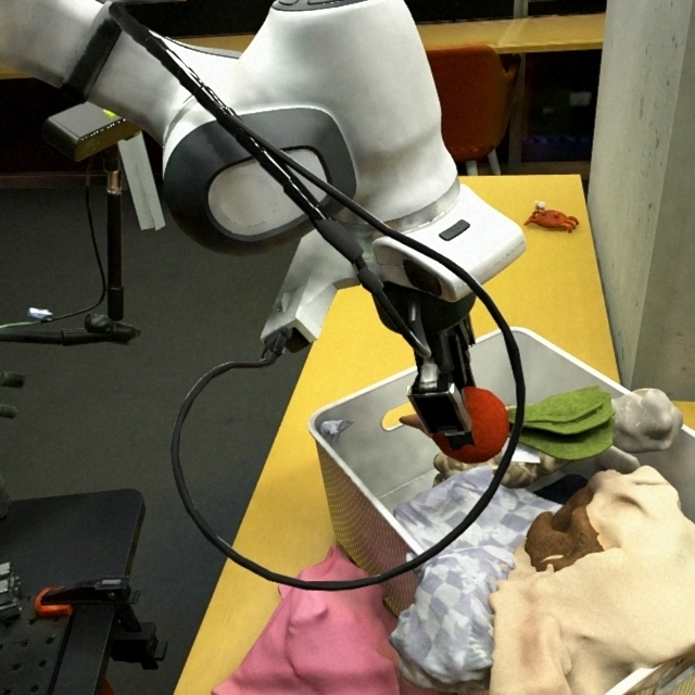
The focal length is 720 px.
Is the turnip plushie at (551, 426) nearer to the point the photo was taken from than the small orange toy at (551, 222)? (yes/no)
yes
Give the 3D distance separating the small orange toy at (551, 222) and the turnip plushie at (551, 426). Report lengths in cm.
87.7 centimetres
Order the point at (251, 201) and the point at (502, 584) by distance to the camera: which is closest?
the point at (251, 201)
